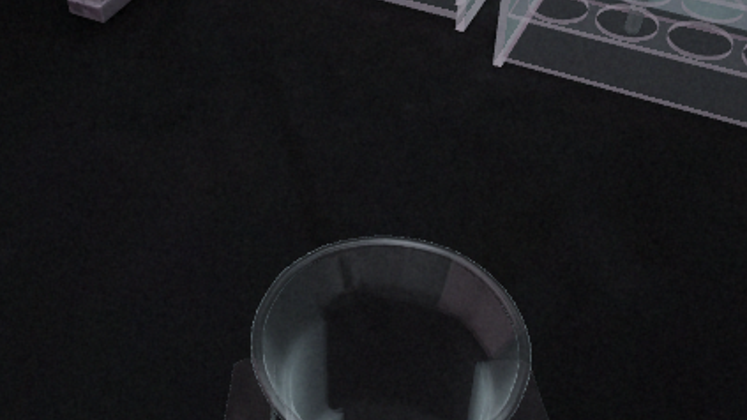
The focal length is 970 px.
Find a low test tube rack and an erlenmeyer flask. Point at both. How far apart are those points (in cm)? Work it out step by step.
Low test tube rack: at (742, 90), depth ≈ 48.5 cm
Erlenmeyer flask: at (375, 419), depth ≈ 20.6 cm
Gap across the image ≈ 21.8 cm
Depth gap = 48.5 - 20.6 = 27.9 cm
Total distance = √(gap across the image² + depth gap²) = √(21.8² + 27.9²) = 35.4 cm
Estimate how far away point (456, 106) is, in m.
0.491
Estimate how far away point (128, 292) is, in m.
0.398
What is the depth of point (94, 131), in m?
0.480
